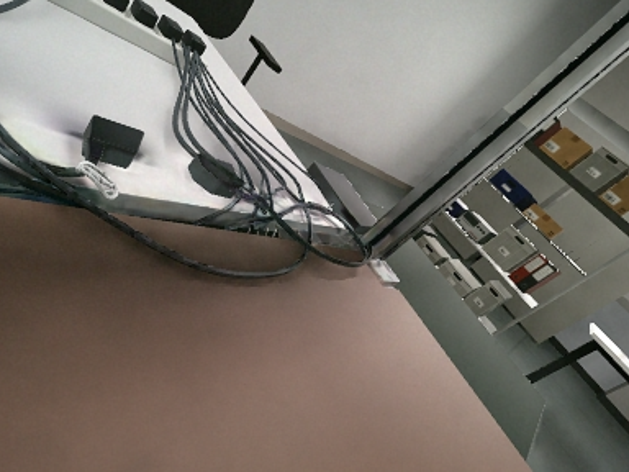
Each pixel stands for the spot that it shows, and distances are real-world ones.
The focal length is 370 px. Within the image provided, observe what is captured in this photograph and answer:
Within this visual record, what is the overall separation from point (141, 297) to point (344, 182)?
1.759ft

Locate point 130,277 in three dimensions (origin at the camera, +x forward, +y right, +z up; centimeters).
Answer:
(23.6, -12.1, -2.8)

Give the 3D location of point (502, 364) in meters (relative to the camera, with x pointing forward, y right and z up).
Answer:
(0.883, 0.421, -0.292)

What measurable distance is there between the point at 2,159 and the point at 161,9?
2.268 feet

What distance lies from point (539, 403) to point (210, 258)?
88.9cm

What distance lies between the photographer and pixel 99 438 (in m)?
0.163

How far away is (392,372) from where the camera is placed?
0.389m

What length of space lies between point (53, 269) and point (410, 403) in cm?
32.9

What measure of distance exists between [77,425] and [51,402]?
0.016 meters

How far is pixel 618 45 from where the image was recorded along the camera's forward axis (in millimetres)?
421

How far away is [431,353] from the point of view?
49.3 cm

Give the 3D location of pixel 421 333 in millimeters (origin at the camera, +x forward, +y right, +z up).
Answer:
(516, 142, -131)

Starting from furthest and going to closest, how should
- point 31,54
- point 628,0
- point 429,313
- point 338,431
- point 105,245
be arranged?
point 429,313 → point 628,0 → point 31,54 → point 338,431 → point 105,245

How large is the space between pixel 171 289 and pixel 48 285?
76 mm

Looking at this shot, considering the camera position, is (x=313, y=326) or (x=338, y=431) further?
(x=313, y=326)

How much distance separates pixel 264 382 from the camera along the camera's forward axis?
25.7 cm

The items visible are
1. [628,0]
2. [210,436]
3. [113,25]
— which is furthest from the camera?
[113,25]

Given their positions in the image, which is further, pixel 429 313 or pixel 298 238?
pixel 429 313

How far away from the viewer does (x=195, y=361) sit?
0.751ft

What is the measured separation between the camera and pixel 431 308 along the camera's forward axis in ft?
2.662

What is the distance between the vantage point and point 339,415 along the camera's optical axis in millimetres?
289

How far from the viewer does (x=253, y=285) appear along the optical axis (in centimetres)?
32.4

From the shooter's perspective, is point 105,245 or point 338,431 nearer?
point 105,245
